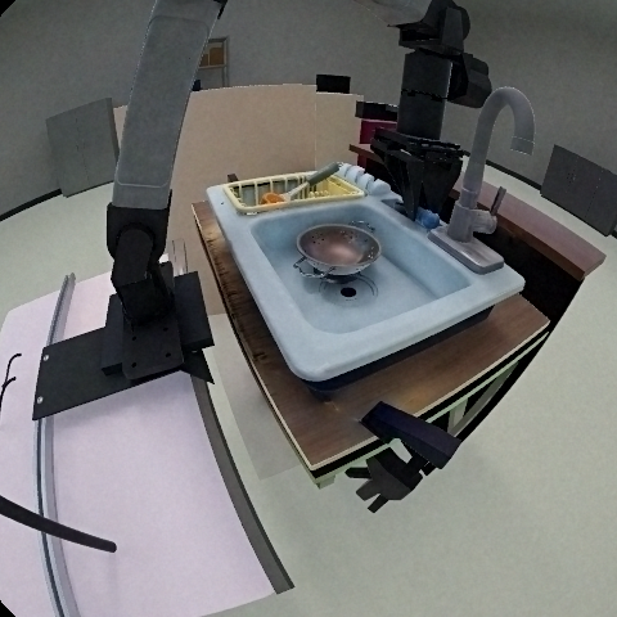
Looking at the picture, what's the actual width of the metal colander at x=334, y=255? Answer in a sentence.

It's about 9.2 centimeters across.

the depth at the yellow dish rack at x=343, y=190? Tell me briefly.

Estimated at 41.5 centimeters.

